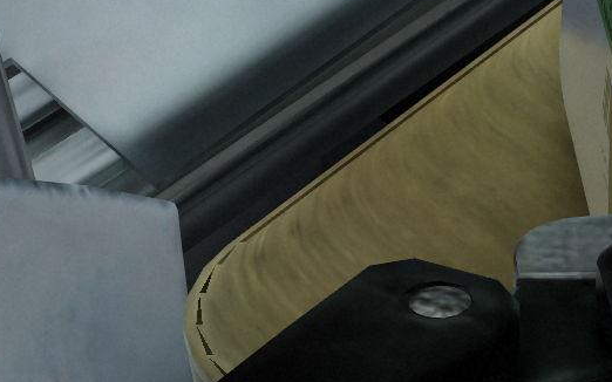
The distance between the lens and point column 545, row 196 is 25.0 centimeters.
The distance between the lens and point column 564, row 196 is 25.0 centimeters.
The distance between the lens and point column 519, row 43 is 27.1 centimeters.
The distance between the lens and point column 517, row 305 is 12.3 centimeters.
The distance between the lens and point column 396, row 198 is 25.2 centimeters.
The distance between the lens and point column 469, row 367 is 11.7 centimeters.
